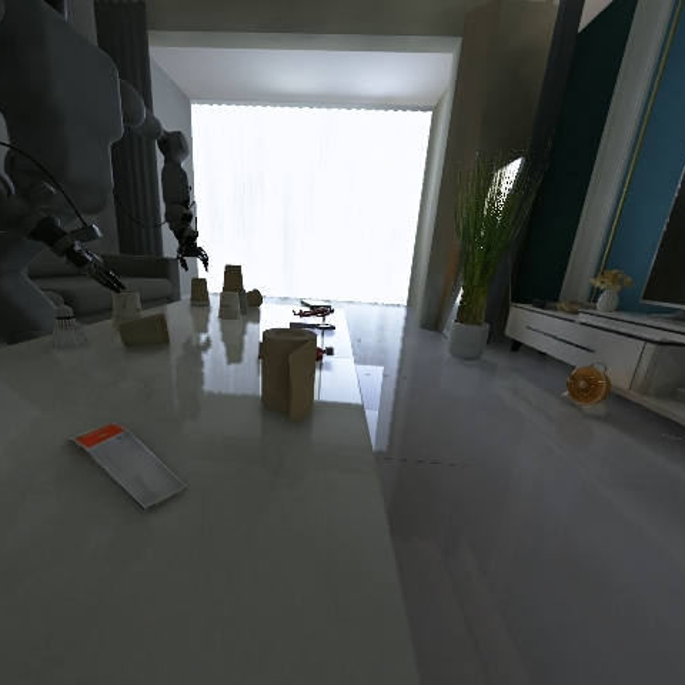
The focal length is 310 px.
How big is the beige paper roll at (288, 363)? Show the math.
Actual size ≈ 11.8 cm
Endpoints: (288, 328), (288, 413)
Size in the image = 413 - 328 = 85 px
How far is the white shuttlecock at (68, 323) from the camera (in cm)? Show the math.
Actual size ≈ 8.0 cm
Endpoints: (68, 307), (68, 346)
Size in the image = 346 - 307 = 39 px
Distance = focal length * actual size / size in the image = 310 * 8.0 / 39 = 63.6 cm
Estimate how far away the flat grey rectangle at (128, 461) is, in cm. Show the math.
Actual size ≈ 4.6 cm
Endpoints: (113, 479), (144, 444)
Size in the image = sqrt((144 - 113)^2 + (479 - 444)^2) = 47 px
Distance = focal length * actual size / size in the image = 310 * 4.6 / 47 = 30.3 cm
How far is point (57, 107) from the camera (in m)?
0.747
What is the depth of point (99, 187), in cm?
90.4
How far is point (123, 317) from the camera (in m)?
0.743
